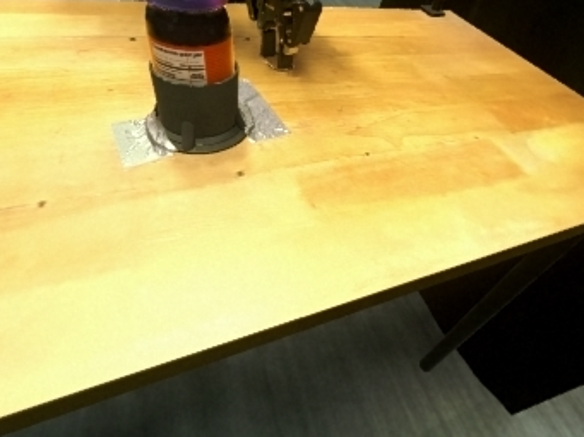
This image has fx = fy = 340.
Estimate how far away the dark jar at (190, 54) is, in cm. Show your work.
Real size ~ 5.8 cm
Endpoints: (190, 12), (190, 85)
Apparent size = 85 - 12 = 73 px
Distance from the camera = focal length * real size / apparent size = 340 * 5.8 / 73 = 27.0 cm
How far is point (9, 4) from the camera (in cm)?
48.8
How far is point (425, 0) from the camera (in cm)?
92.2
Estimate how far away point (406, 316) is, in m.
1.167
